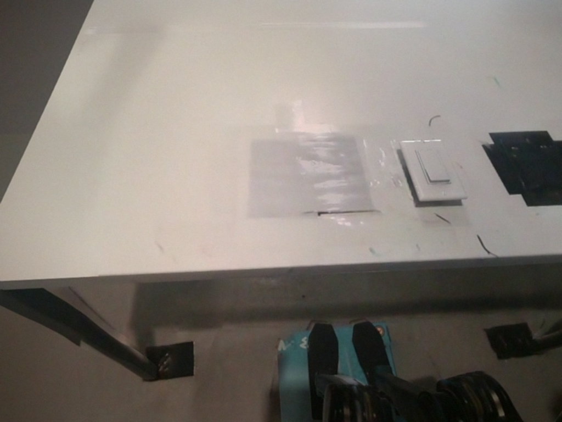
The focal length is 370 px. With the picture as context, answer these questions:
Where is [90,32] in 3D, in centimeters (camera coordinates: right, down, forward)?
(-38.9, -36.5, 75.2)

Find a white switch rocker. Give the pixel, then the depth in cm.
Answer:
[429, 166], 51.9 cm

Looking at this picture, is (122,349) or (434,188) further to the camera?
(122,349)

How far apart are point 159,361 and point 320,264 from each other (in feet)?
2.804

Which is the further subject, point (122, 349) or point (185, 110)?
point (122, 349)

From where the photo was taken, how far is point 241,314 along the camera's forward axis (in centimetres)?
119.3

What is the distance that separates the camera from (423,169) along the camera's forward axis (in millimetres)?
517

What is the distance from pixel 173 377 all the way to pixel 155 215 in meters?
0.770

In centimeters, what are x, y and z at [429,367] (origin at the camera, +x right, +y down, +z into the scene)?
(44.9, 47.3, 111.2)

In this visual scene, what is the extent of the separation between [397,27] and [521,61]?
0.835 ft

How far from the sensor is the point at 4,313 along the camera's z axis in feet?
3.857

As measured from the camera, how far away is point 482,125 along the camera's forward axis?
0.616 m

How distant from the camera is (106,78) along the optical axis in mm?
666

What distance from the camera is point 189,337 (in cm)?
114.7

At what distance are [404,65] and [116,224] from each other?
23.28 inches

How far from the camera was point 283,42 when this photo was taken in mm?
748

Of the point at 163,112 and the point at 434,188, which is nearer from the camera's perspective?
the point at 434,188

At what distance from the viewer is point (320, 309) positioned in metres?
1.209
